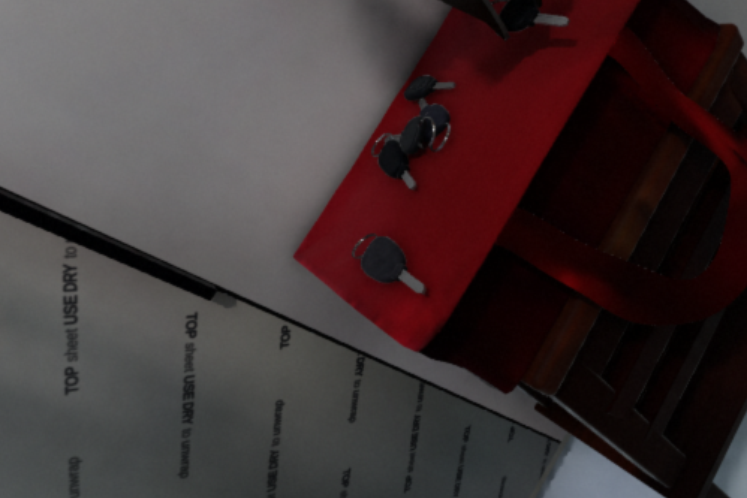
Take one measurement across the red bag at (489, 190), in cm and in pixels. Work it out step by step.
Actual size ≈ 31.8 cm
Edges: (306, 268), (697, 104)
Apparent size = √((697 - 306)² + (268 - 104)²) = 424 px
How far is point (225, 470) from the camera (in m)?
0.509
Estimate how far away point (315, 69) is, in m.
0.456
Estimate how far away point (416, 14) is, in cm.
49.5
